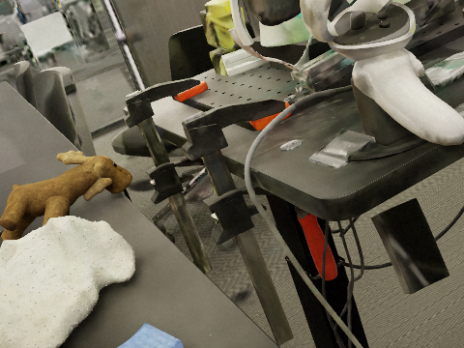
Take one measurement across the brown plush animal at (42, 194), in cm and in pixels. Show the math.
Actual span ≈ 18.6 cm
Opposite edges: (3, 213), (113, 161)
Span in the image = √((113 − 3)² + (213 − 161)²) = 122 px
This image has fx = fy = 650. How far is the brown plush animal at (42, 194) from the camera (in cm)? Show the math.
Distance = focal length × actual span ÷ span in the image = 650 × 18.6 ÷ 122 = 99.1 cm
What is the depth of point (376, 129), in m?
0.495
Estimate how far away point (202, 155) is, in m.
0.587
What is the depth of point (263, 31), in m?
0.745
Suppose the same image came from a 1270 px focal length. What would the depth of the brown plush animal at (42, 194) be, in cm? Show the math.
Distance = focal length × actual span ÷ span in the image = 1270 × 18.6 ÷ 122 = 193.6 cm
